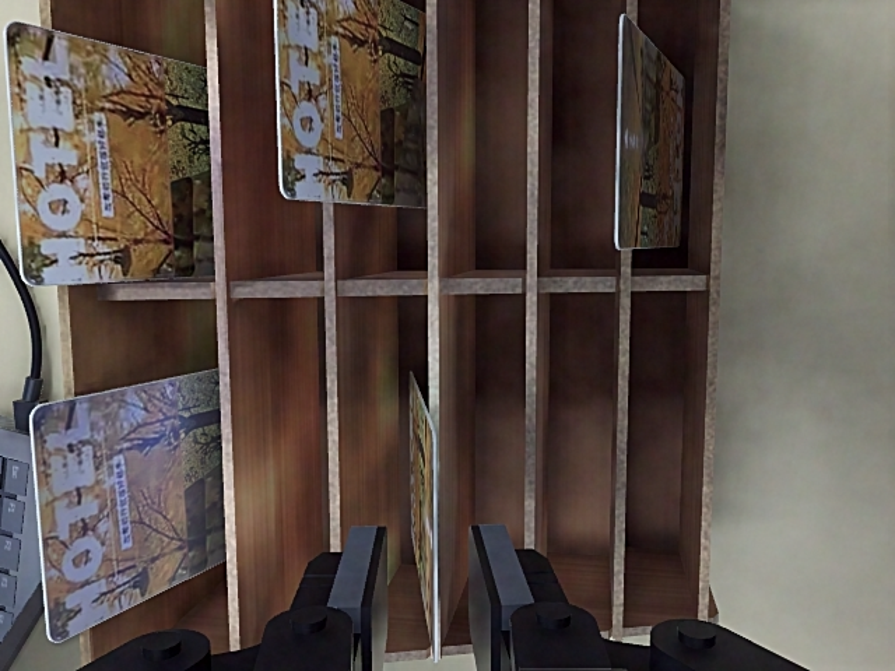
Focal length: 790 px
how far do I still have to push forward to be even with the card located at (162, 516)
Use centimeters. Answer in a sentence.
The fingertips would draw even with the card located at (162, 516) after a forward move of 5.4 cm.

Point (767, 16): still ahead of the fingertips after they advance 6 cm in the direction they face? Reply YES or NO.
YES.

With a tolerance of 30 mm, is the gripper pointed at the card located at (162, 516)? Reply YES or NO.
NO.

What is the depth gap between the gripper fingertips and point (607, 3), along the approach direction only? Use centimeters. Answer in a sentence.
The along-axis distance from the fingertips to point (607, 3) works out to 11.6 cm.

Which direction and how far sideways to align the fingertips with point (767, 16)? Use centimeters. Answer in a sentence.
The lateral offset of point (767, 16) from the gripper fingertips is 12.1 cm to the right.

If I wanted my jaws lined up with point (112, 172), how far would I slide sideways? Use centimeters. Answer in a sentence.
The lateral move that lines the hand up with point (112, 172) is 7.2 cm to the left.

